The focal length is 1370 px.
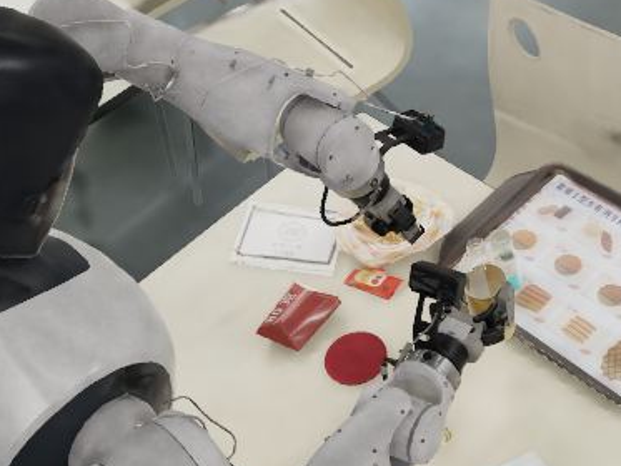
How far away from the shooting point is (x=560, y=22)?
218.1cm

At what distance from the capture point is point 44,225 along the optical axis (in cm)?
127.6

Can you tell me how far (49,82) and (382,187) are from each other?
0.608 meters

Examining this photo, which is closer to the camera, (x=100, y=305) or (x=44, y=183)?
(x=44, y=183)

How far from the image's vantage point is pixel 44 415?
4.197 ft

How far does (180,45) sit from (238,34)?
1.435 m

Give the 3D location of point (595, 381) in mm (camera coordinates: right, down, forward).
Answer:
(383, 201, 1831)

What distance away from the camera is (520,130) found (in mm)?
2428

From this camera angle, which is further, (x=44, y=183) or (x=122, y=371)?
(x=122, y=371)

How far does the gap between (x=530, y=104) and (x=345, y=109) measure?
826 mm

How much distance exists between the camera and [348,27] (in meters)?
2.951

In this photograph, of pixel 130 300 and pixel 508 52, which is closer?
pixel 130 300

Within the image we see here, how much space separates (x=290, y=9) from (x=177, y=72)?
1.510m

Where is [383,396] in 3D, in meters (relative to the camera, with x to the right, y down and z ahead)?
(0.088, 0.196, 1.643)

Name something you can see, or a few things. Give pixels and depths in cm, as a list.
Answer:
- small red packet [380,280]: 202.7 cm
- dark tray [516,188]: 206.8 cm
- red round coaster [355,358]: 195.4 cm

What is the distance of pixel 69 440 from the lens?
4.278 ft

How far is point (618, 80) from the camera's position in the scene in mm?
2143

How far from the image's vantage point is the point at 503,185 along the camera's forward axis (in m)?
2.079
